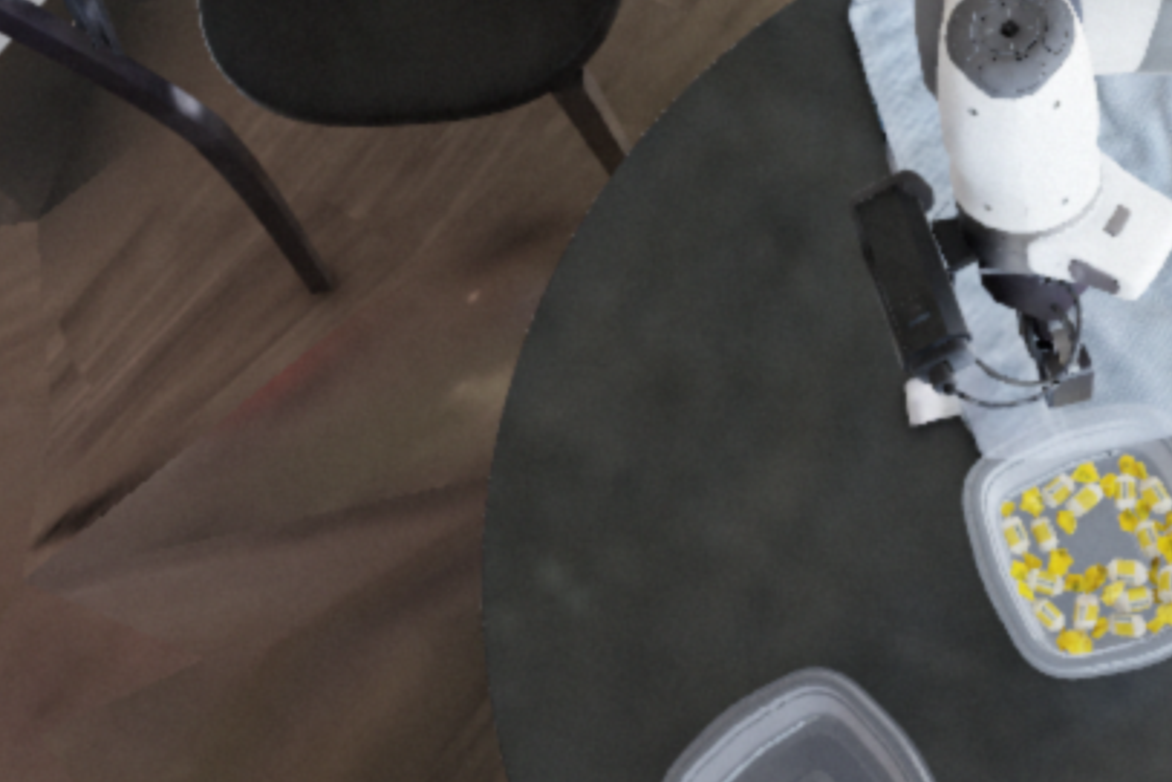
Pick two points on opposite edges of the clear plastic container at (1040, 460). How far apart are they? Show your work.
Physical span ≈ 18.2 cm
Edge pixels: (1044, 421), (1163, 660)
Apparent span = √((1163 - 1044)² + (660 - 421)²) = 267 px
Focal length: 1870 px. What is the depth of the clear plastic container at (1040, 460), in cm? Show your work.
Depth = focal length × physical span / apparent span = 1870 × 18.2 / 267 = 127.5 cm
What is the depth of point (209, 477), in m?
2.295
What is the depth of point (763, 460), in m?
1.413
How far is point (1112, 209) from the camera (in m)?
1.089
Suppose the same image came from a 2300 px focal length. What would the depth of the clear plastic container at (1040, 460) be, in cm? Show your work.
Depth = focal length × physical span / apparent span = 2300 × 18.2 / 267 = 156.8 cm
